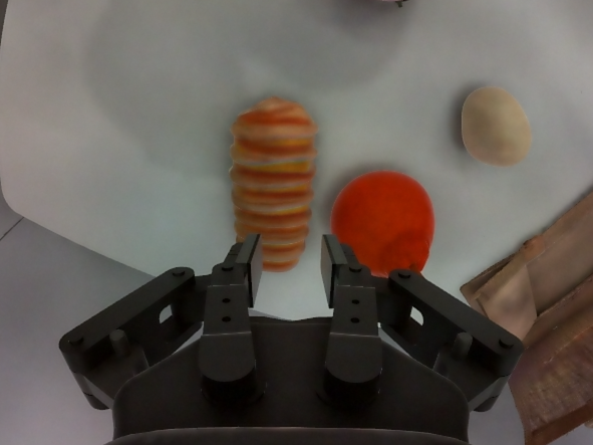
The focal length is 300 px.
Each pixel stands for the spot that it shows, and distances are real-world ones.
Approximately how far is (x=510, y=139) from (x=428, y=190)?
9.4 cm

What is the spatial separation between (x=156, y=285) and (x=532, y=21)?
0.315m

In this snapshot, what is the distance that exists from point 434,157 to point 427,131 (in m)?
0.024

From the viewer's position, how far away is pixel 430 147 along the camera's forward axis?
0.224m

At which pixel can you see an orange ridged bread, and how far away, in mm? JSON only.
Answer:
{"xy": [269, 198], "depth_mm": 209}

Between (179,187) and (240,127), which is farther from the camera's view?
(179,187)

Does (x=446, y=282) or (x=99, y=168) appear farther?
(x=446, y=282)

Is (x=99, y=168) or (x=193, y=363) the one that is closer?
(x=193, y=363)

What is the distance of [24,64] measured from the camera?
0.172 meters

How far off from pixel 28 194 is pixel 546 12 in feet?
1.803

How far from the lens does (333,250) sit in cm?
13.3

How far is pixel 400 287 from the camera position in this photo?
3.98 inches

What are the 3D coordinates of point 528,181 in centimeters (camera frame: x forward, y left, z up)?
(23.8, -23.2, 4.0)

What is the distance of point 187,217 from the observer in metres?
0.263

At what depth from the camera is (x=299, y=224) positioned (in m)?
0.224

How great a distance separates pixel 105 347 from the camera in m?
0.068

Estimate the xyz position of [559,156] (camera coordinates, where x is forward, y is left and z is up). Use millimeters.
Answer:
(220, -269, 66)

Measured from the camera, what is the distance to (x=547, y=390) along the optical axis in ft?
0.815
